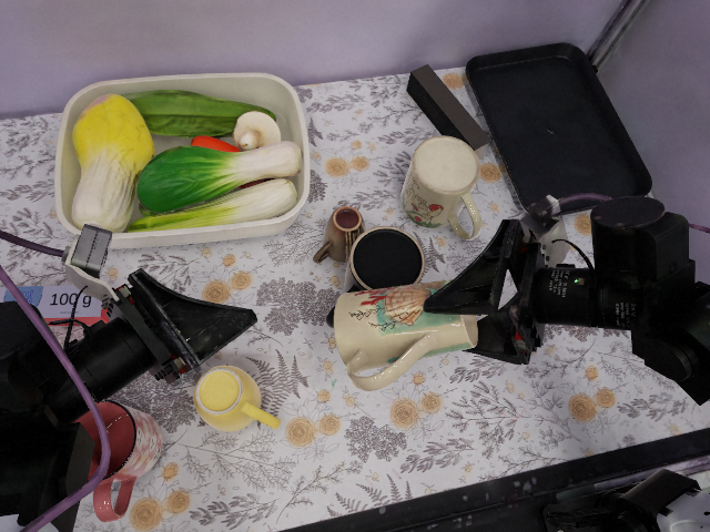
Q1. What's the distance to the cream mug at (442, 188) from the camera position? (in centimeters)
A1. approximately 74.1 cm

Q2. What's the distance to the beige patterned mug at (388, 317) from the camera position? (in centimeters)
A2. approximately 53.9 cm

Q3. What's the distance to the black baking tray at (564, 141) from the camera position? (in centimeters)
A3. approximately 92.1 cm

